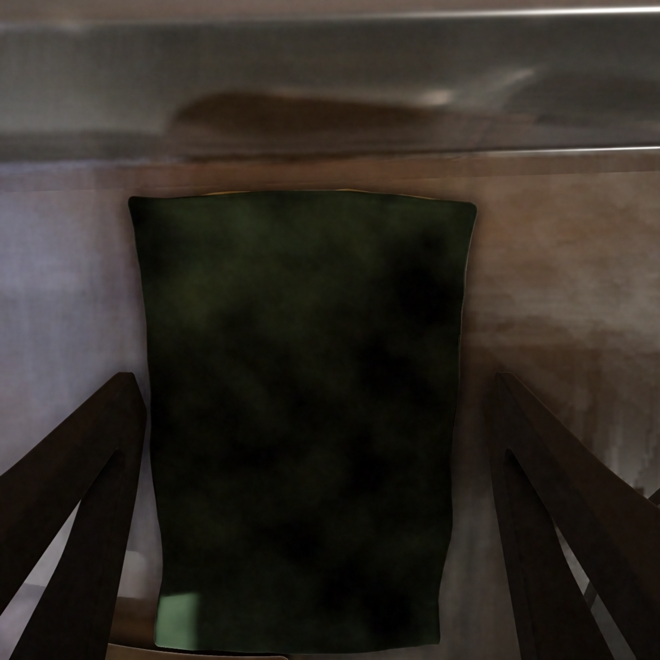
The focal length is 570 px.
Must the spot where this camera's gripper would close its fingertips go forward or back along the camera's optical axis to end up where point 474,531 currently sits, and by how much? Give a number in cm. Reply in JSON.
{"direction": "forward", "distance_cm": 2.4}

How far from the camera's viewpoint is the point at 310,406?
114mm

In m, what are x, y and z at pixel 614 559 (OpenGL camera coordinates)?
(0.035, -0.028, -0.070)

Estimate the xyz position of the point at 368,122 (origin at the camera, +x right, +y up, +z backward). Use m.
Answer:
(0.008, 0.043, -0.118)

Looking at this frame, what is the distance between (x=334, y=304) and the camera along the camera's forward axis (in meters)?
0.111

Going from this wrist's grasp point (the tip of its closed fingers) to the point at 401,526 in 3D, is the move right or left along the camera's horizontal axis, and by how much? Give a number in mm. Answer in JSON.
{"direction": "right", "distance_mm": 18}

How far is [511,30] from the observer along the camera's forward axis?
0.099 m

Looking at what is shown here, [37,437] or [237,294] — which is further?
[37,437]

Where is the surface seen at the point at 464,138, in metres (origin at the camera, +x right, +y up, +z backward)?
(0.029, 0.041, -0.123)

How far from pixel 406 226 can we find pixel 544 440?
4.5 centimetres

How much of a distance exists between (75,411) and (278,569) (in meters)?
0.054

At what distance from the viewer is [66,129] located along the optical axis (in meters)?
0.117

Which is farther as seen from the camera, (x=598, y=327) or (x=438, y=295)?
(x=598, y=327)

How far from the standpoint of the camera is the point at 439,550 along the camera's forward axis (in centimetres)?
12.1

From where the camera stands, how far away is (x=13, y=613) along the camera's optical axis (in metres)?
0.146

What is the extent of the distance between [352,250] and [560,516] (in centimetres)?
5.8

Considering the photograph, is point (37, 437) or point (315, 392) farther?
point (37, 437)

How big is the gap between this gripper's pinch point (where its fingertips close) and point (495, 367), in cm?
4.6

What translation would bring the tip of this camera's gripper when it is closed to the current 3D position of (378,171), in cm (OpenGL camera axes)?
(1.4, 4.8, -0.9)

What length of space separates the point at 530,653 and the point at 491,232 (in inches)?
3.31

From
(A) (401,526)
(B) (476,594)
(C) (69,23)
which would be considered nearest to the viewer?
(C) (69,23)

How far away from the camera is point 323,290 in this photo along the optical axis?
0.110m

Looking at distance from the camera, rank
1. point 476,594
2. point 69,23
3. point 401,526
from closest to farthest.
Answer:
point 69,23, point 401,526, point 476,594

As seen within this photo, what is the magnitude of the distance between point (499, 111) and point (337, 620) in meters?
0.113

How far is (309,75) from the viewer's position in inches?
4.19

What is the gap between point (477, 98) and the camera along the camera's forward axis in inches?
4.44
